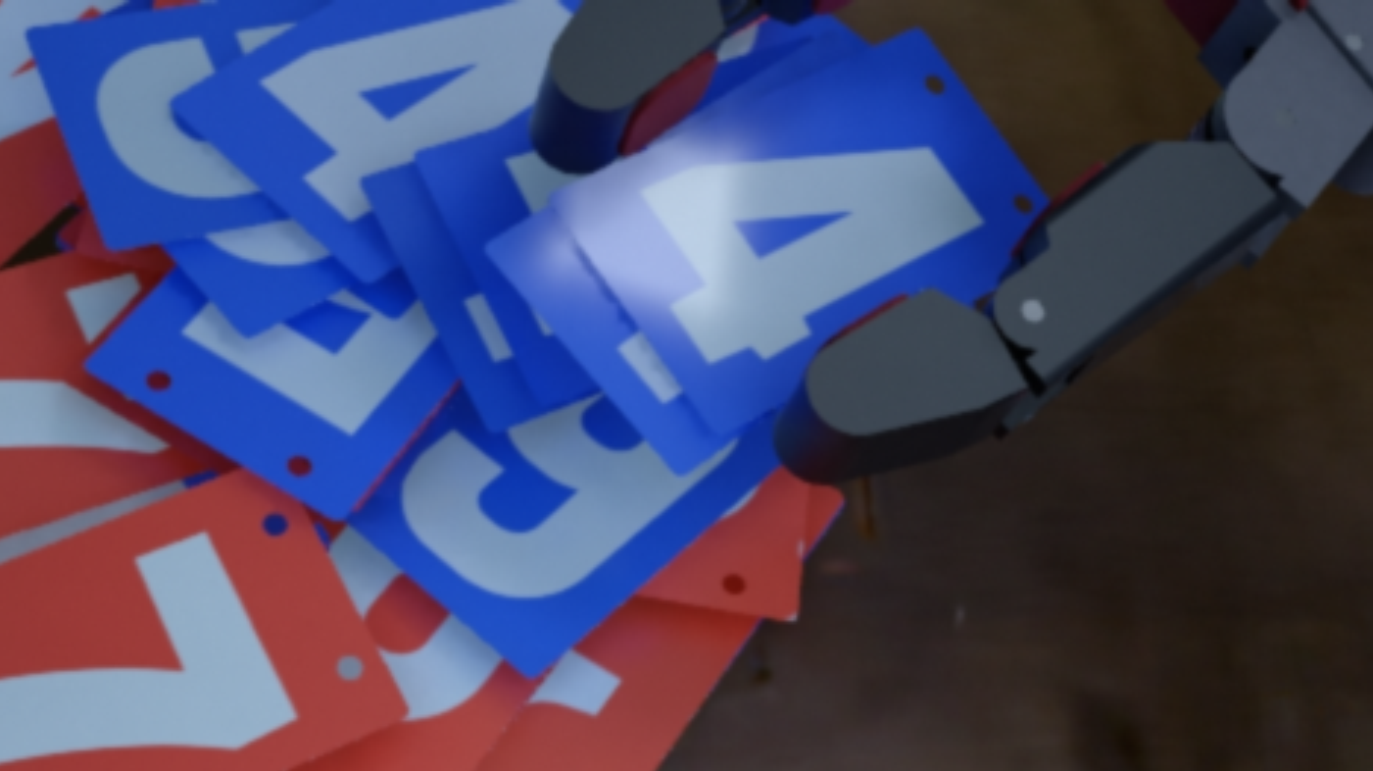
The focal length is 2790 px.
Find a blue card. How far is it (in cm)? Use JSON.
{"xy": [560, 257], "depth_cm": 72.1}
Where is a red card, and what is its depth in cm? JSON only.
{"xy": [48, 663], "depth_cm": 68.2}
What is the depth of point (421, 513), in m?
0.733
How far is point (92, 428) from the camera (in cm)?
72.3
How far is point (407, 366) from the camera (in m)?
0.738
